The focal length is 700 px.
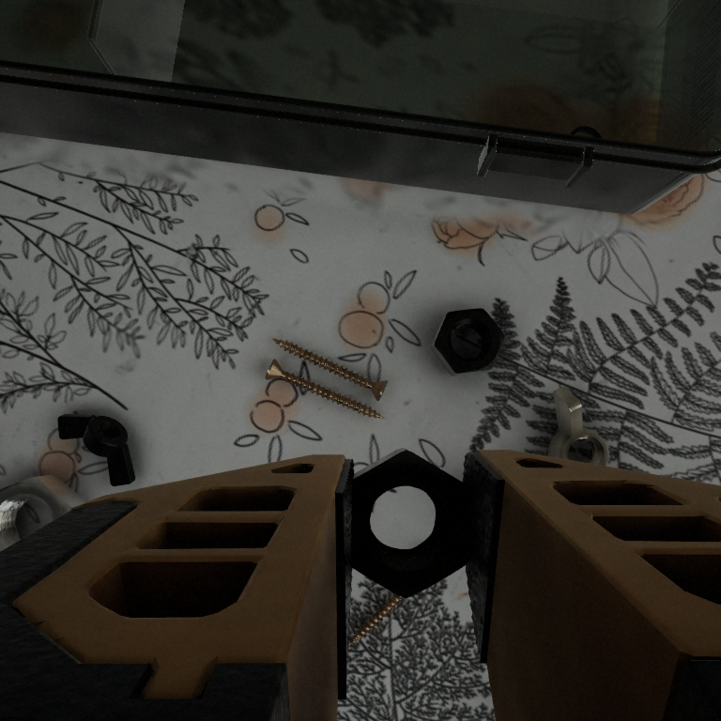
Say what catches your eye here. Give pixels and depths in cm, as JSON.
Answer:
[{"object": "wing nut", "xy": [576, 430], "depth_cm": 19.0}, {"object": "black nut", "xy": [451, 494], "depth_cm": 9.4}, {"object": "brass screw", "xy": [273, 368], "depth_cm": 19.7}]

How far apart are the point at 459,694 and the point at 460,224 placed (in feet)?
0.437

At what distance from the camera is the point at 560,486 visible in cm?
7.7

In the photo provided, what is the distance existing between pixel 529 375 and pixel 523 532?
0.137 metres

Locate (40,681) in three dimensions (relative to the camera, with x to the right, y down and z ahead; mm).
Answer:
(-16, 16, 35)

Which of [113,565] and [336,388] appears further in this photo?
[336,388]

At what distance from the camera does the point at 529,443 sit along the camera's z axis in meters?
0.201

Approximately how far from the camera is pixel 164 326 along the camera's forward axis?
0.204 m

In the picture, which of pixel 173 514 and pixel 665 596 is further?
pixel 173 514

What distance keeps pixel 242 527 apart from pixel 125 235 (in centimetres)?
16.3

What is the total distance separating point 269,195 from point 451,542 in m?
0.142

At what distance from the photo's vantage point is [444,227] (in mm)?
208

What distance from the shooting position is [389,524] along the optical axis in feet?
0.652

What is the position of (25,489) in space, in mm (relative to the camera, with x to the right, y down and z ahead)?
(-89, 34, 186)

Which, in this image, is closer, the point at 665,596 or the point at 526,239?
the point at 665,596

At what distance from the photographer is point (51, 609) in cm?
4.5

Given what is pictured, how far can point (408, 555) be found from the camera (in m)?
0.099

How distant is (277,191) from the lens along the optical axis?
209 millimetres
